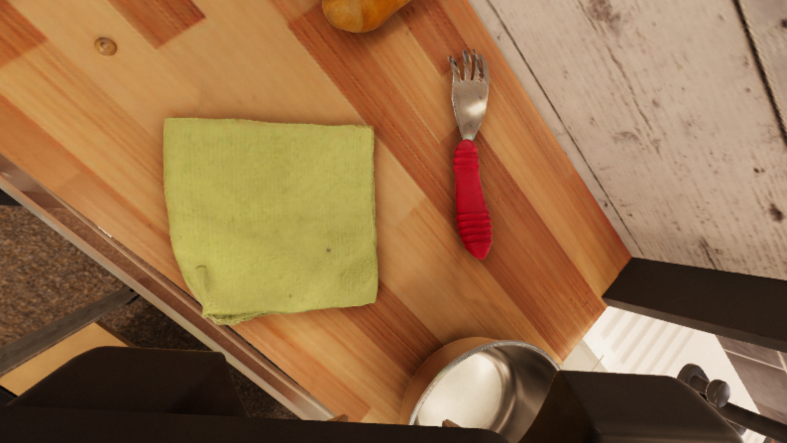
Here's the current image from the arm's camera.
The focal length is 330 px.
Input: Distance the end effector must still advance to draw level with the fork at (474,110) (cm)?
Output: 11.7 centimetres
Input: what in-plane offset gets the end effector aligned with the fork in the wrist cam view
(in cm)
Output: 4.6 centimetres right, then 12.9 centimetres up
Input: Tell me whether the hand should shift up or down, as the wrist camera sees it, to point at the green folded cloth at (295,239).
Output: up
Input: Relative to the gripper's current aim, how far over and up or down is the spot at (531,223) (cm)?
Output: 9.5 centimetres right, then 5.0 centimetres up
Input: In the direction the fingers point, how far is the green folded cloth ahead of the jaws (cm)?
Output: 6.2 centimetres
